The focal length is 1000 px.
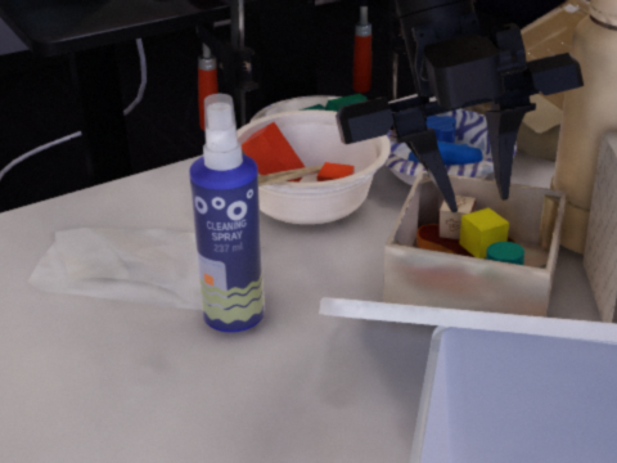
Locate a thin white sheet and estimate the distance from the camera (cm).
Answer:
(142, 259), 88.1 cm

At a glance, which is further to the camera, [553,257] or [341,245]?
[341,245]

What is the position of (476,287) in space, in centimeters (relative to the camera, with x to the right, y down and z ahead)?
(13.2, 4.4, 78.2)

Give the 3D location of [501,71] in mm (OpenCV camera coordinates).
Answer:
(135, -112, 695)

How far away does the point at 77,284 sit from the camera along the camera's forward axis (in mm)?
856

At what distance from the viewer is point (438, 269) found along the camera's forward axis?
785 millimetres

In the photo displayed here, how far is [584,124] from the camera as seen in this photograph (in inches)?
32.40

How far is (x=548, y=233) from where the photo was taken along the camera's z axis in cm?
87.2

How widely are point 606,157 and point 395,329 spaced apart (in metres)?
0.22

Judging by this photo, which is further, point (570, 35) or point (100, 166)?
point (100, 166)

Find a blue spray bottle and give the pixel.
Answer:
[219, 225]

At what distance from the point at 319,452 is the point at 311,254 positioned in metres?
0.25

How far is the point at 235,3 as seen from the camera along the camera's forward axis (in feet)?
3.33

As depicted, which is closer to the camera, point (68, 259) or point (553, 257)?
point (553, 257)

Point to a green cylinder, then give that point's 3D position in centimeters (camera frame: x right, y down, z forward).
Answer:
(513, 256), at (15.9, 1.9, 77.1)

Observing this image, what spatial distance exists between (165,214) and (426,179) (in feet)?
0.83

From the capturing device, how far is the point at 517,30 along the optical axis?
2.290ft

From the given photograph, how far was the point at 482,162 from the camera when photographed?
3.121 feet

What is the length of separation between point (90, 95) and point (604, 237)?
53.76 inches

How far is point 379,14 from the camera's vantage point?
3.782ft
